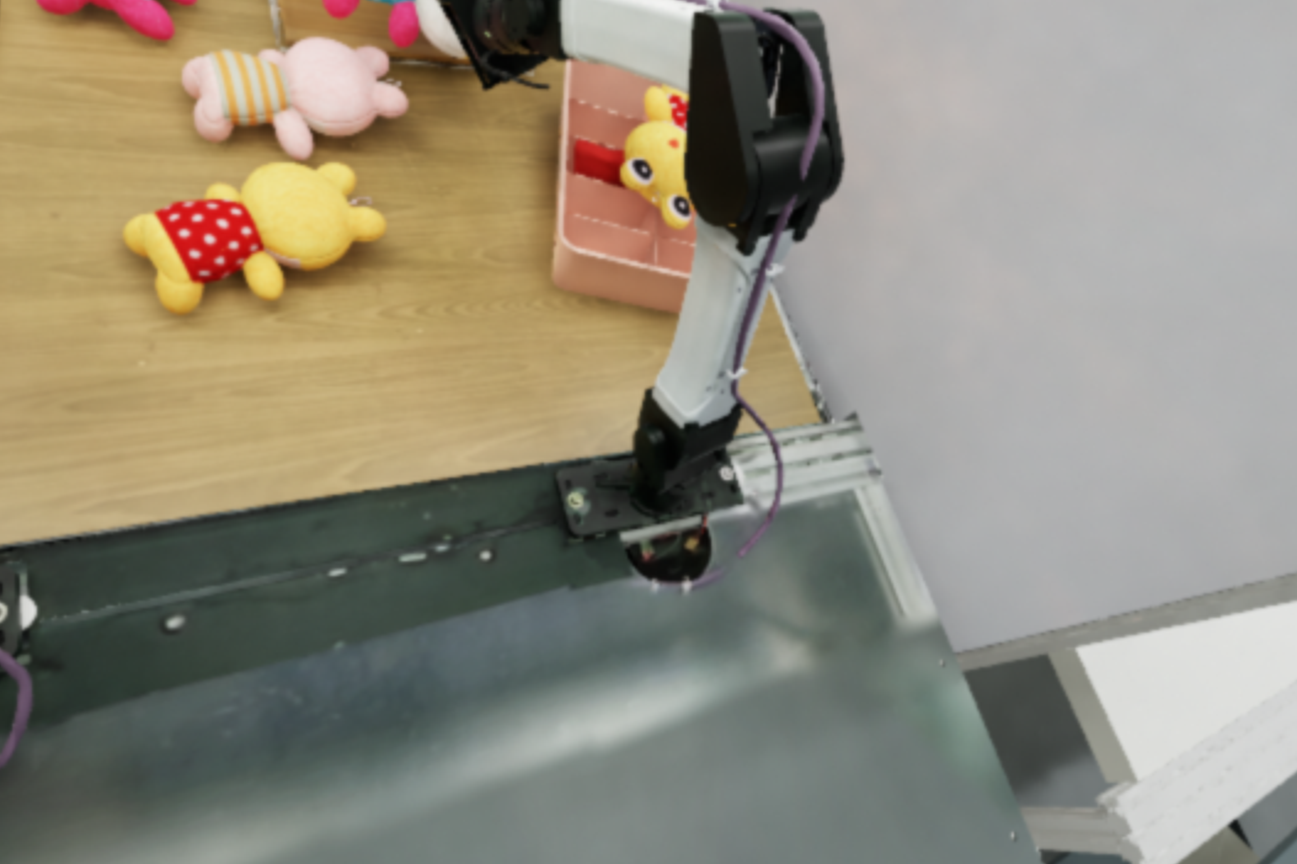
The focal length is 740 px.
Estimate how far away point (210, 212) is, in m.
0.656
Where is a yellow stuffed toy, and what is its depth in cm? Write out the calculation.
Location: (220, 235)
Opposite edges: (240, 194), (280, 292)
Size in the image = sqrt((280 - 240)^2 + (292 - 194)^2) = 106 px
Real size ≈ 9.8 cm
Distance = focal length * real size / size in the image = 740 * 9.8 / 106 = 68.4 cm
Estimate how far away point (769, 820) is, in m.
0.692
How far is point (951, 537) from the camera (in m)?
0.838
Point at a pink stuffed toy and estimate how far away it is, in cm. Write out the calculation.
Location: (335, 102)
Opposite edges: (289, 49), (304, 159)
Size in the image = sqrt((304 - 289)^2 + (159 - 49)^2) = 111 px
Real size ≈ 11.0 cm
Distance = focal length * real size / size in the image = 740 * 11.0 / 111 = 73.3 cm
